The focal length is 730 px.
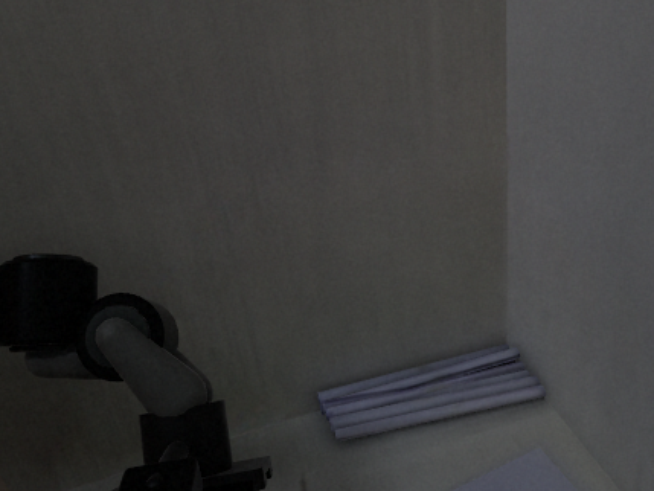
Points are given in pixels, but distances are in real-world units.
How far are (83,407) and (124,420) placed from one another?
3.9cm

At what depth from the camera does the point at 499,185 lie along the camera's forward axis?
0.658 m

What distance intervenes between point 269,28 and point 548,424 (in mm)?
437

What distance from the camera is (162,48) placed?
20.45 inches

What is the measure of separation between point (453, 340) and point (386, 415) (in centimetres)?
10.6

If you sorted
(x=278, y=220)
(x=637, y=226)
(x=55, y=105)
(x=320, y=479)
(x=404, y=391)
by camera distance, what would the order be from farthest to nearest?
(x=404, y=391), (x=320, y=479), (x=278, y=220), (x=55, y=105), (x=637, y=226)

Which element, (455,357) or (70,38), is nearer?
(70,38)

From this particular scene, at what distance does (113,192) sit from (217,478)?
0.232 meters

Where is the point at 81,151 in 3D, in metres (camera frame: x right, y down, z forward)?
(-0.178, -0.068, 0.541)

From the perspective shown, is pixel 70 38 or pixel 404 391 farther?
pixel 404 391

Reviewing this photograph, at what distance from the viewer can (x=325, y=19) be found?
0.540m

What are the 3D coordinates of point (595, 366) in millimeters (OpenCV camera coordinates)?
(222, 100, 591)

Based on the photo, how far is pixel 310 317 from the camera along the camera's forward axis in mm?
674

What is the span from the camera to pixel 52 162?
53.9cm

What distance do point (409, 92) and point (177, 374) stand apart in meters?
0.287

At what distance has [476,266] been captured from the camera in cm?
69.9

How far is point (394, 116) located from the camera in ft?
1.952

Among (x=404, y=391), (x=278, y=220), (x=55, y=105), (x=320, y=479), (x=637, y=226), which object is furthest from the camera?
(x=404, y=391)

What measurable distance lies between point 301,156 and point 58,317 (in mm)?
222

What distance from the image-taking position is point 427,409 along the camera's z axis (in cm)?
70.1

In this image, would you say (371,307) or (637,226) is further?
(371,307)

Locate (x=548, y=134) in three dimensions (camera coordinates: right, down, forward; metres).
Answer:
(0.174, -0.087, 0.564)

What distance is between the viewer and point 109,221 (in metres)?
0.574
